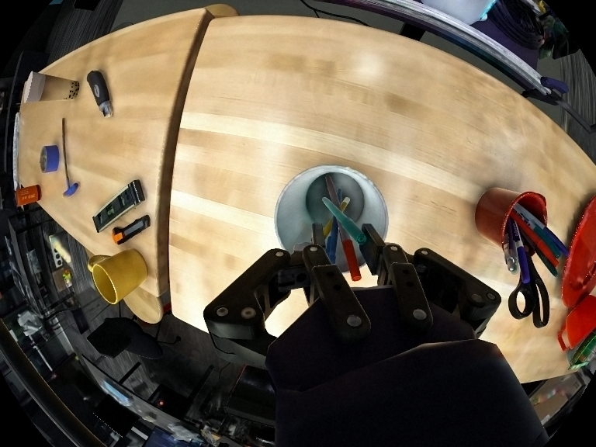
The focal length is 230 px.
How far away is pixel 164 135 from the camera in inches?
12.71

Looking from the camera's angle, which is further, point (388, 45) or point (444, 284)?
point (388, 45)

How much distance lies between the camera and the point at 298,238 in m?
0.238

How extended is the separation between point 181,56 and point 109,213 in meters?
0.346

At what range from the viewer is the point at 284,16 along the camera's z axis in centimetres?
24.1

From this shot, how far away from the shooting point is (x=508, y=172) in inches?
9.26

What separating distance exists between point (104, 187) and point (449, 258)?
0.685m

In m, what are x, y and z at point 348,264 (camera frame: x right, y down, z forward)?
(0.044, 0.035, 0.193)

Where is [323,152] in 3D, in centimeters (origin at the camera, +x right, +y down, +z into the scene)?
(3.3, -9.3, 28.8)

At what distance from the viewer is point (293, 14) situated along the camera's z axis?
3.271 feet

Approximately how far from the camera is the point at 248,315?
0.076m

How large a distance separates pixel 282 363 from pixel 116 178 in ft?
1.653

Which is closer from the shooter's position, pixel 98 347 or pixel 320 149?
pixel 320 149

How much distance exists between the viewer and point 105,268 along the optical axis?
1.011ft

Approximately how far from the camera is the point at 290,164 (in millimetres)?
300

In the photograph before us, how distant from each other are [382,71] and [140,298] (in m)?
1.242

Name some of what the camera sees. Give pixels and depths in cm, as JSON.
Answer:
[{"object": "red mug", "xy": [491, 214], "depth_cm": 21.8}, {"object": "black scissors", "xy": [528, 289], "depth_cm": 15.6}, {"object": "yellow mug", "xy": [127, 268], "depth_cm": 34.9}]

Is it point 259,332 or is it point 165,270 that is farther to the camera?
point 165,270
